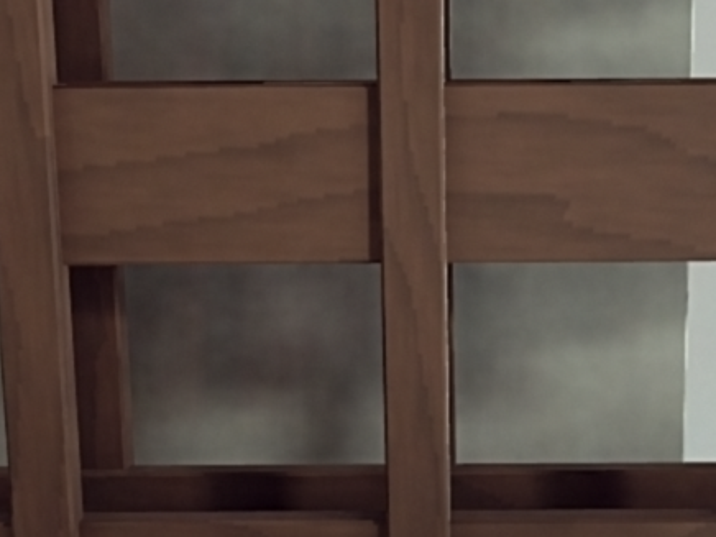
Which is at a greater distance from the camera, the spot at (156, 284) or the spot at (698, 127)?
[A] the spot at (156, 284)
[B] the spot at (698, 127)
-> [A] the spot at (156, 284)
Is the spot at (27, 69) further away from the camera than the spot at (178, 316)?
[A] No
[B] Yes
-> [A] No
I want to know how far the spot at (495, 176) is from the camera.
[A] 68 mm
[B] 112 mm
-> [B] 112 mm
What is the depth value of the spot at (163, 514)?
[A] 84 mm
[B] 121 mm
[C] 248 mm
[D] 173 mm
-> [B] 121 mm
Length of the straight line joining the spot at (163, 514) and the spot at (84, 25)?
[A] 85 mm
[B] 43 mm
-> [B] 43 mm
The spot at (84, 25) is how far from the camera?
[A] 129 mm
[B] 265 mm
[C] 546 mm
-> [A] 129 mm
